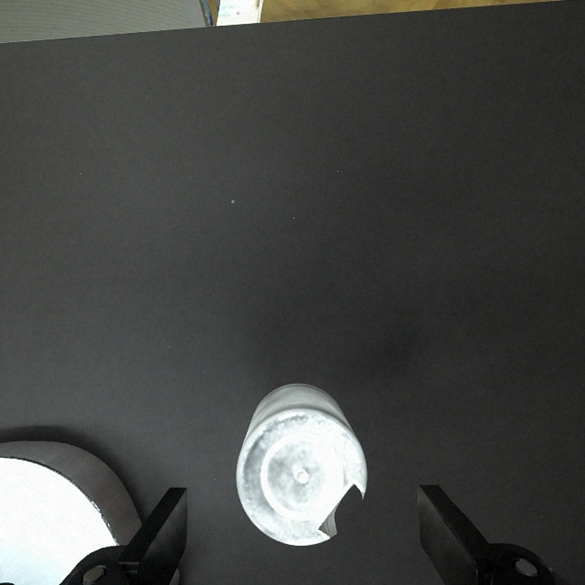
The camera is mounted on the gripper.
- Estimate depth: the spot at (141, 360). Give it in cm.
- 18.7 centimeters
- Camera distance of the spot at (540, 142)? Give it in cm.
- 20.2 centimeters
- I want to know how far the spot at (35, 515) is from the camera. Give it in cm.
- 15.8 centimeters
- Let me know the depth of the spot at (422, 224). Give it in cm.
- 19.6 centimeters
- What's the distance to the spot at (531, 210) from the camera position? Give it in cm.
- 19.7 centimeters
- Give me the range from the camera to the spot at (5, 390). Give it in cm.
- 18.5 centimeters
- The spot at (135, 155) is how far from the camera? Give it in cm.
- 20.0 centimeters
